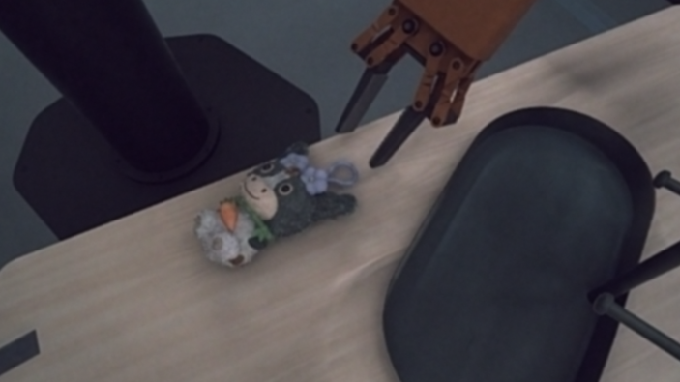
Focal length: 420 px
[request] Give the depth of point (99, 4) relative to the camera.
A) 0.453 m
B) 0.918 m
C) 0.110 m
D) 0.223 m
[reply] A) 0.453 m
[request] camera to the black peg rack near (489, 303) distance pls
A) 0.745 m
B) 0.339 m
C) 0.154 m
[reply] B) 0.339 m
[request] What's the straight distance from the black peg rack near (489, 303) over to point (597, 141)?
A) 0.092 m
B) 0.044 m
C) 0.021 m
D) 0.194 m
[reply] D) 0.194 m
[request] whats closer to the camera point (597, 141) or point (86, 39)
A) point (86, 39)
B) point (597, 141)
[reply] B) point (597, 141)
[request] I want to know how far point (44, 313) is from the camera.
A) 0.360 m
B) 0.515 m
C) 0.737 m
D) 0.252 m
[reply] A) 0.360 m
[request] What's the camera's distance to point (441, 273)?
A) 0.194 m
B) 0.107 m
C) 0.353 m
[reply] C) 0.353 m
